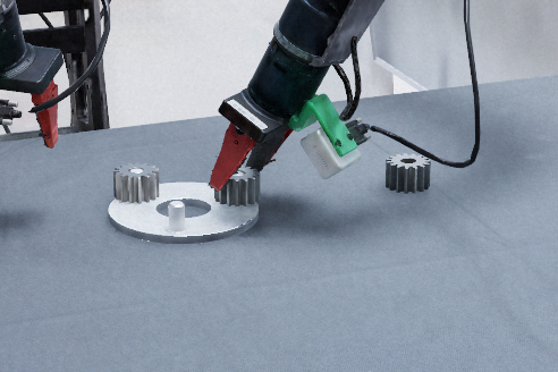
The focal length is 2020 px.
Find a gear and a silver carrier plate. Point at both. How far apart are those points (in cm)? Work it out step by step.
Gear: pixel (126, 186), depth ≈ 185.6 cm
Silver carrier plate: pixel (140, 223), depth ≈ 181.0 cm
Offset in the image plane ≈ 3.9 cm
Depth offset = 185.6 − 181.0 = 4.6 cm
Straight-line distance = √(offset in the image plane² + depth offset²) = √(3.9² + 4.6²) = 6.0 cm
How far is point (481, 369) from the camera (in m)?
1.552
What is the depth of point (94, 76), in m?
2.355
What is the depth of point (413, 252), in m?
1.770
